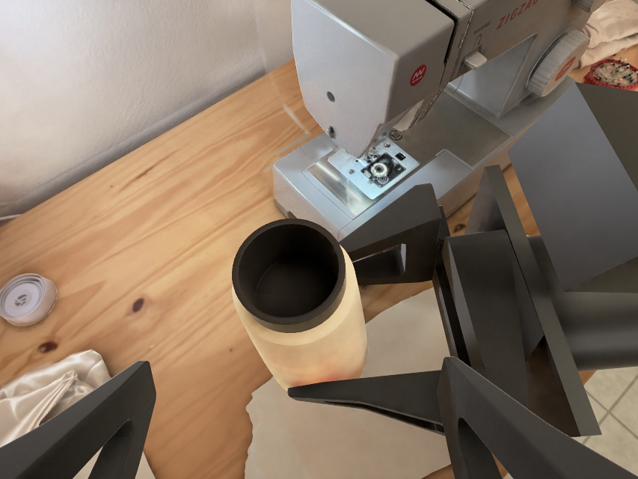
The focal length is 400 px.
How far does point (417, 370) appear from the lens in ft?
1.47

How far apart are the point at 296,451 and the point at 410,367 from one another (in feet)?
0.49

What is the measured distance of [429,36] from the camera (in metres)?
0.28

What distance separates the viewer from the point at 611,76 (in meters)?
0.59

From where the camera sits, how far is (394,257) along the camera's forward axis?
0.703 feet

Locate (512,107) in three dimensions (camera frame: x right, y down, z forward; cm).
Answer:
(24.2, -16.5, 52.0)

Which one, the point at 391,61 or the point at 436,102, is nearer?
the point at 391,61

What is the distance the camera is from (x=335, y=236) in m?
0.45

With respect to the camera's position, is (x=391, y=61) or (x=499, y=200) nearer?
(x=499, y=200)

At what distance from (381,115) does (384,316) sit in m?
0.24

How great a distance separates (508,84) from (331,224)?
259 millimetres

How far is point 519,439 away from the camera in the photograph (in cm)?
7.2

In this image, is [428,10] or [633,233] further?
[428,10]

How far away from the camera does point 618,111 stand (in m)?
0.10

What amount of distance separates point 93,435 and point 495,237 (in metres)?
0.14

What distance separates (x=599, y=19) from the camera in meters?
0.67

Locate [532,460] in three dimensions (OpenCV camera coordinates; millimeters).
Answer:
(35, 36, 68)
